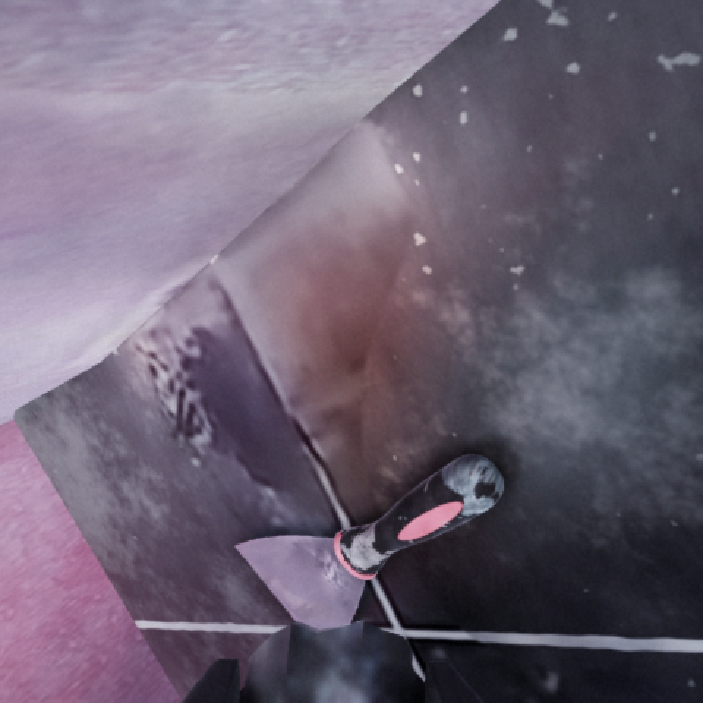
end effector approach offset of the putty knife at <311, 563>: 31.9 cm
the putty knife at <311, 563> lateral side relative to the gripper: left
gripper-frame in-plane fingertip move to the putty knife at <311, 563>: left: 1.2 cm; down: 20.8 cm
